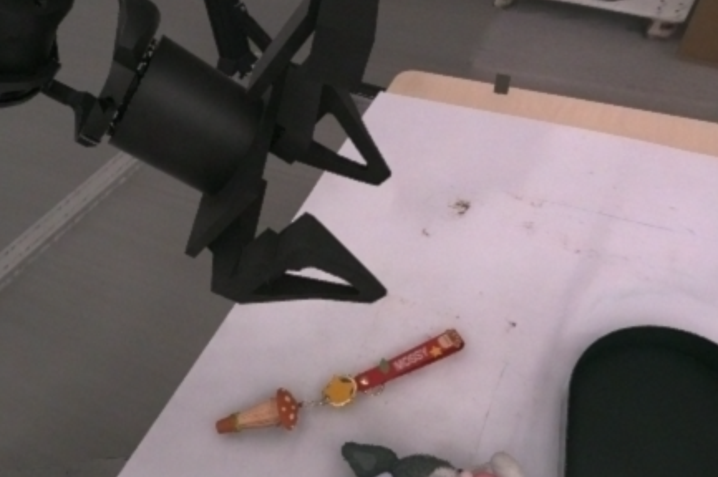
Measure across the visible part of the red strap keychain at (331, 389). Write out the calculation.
Real size: about 21.9 cm
Endpoints: (223, 433), (461, 337)
Size in the image = sqrt((461 - 223)^2 + (433 - 337)^2) = 257 px
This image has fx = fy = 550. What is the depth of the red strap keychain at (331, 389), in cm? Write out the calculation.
Depth = focal length * real size / size in the image = 550 * 21.9 / 257 = 46.9 cm
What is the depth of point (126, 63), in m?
0.224
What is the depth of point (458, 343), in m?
0.474
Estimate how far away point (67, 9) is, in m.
0.221
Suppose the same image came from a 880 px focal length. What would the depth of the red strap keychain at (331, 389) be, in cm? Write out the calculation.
Depth = focal length * real size / size in the image = 880 * 21.9 / 257 = 75.0 cm
